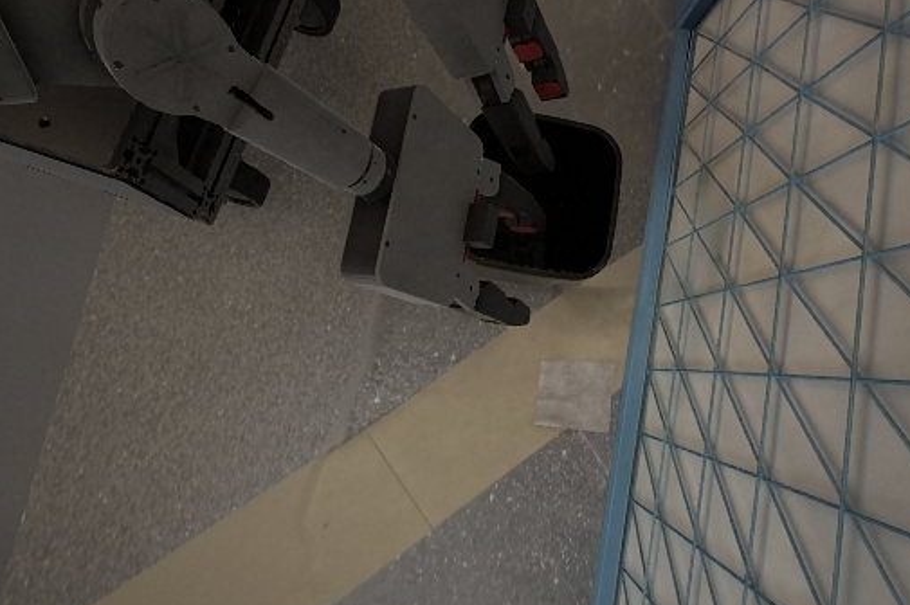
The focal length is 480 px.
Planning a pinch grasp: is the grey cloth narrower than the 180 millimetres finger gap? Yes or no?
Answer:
yes
